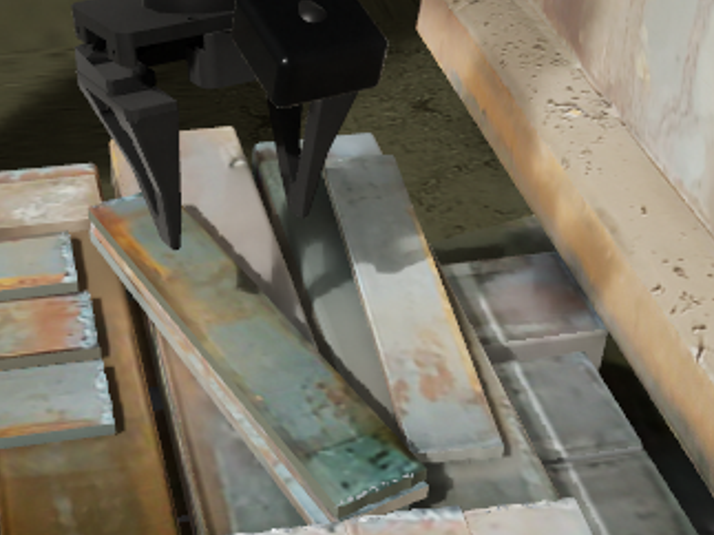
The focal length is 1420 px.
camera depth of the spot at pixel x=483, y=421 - 61.4 cm
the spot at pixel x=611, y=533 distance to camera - 62.7 cm
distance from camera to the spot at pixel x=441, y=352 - 64.9 cm
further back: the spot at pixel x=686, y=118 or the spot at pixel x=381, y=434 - the spot at pixel x=686, y=118
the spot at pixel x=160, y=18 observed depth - 53.9 cm
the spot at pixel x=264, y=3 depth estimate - 48.7 cm
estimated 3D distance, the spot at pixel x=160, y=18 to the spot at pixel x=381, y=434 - 18.9 cm
